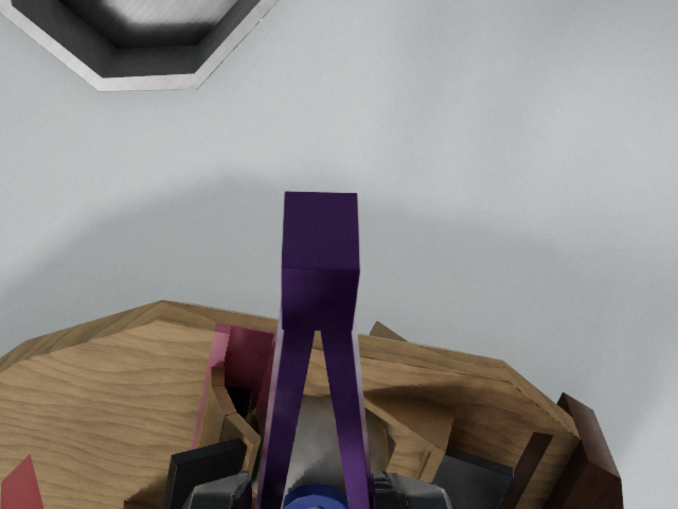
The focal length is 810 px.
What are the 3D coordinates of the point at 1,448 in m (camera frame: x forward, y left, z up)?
(0.229, 0.097, -0.055)

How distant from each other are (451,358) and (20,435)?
12.3 centimetres

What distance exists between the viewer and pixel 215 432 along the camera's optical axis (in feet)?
0.681

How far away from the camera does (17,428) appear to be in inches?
8.86

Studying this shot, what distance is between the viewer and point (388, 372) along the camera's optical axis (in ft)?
0.711

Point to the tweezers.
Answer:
(308,249)

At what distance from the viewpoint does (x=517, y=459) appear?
0.773 ft

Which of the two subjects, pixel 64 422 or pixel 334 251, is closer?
pixel 334 251

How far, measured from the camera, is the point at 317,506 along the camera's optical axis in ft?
0.693

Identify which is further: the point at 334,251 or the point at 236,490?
the point at 236,490

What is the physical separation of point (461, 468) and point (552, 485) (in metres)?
0.045

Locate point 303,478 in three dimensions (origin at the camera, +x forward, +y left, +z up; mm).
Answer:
(214, 9, -59)

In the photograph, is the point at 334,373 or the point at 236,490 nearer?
the point at 334,373

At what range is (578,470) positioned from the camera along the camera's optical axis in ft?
0.753

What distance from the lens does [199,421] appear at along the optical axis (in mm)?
225

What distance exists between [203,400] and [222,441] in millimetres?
27

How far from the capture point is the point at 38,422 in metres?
0.224
